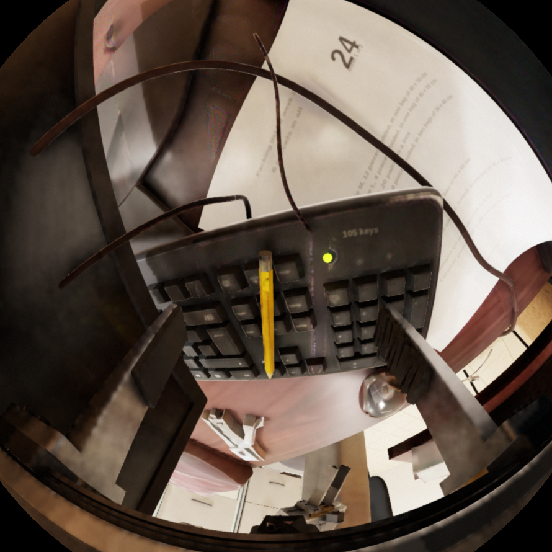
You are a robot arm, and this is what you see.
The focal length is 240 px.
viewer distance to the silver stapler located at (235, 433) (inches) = 11.5
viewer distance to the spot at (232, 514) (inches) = 37.1
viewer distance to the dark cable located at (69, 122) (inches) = 2.6
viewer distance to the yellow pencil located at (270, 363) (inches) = 7.1
